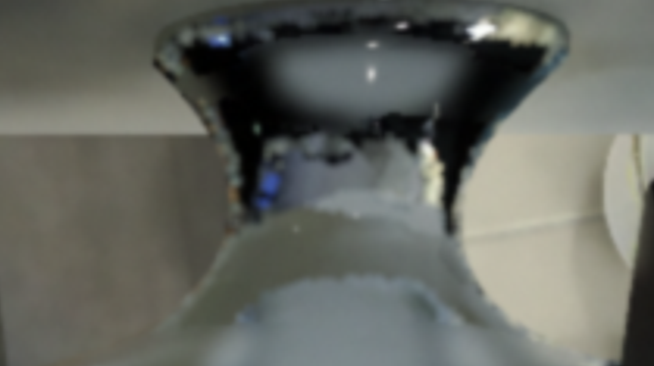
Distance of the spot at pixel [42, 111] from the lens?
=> 8.9 cm.
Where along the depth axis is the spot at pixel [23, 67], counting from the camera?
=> 7.6 cm.
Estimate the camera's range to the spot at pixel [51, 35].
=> 6.9 cm.
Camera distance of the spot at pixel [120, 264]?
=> 147.8 cm.
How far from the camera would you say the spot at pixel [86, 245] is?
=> 147.9 cm.
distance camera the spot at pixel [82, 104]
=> 8.7 cm.
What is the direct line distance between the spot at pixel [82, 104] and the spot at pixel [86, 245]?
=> 140.8 cm.
